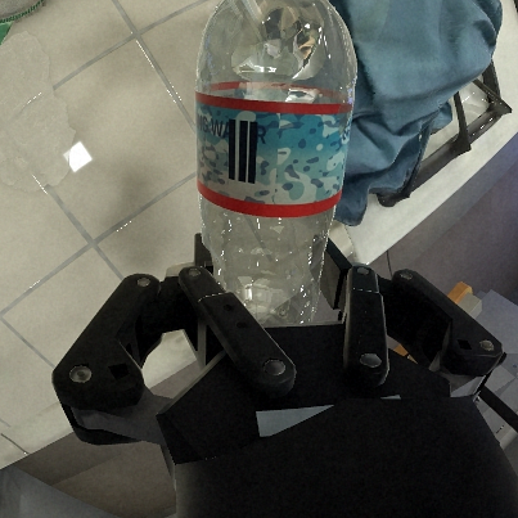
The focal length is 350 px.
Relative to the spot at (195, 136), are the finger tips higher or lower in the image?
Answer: Lower
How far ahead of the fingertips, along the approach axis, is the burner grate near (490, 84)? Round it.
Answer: About 0.19 metres
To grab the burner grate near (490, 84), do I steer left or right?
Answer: Right
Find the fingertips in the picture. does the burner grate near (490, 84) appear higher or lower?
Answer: Higher
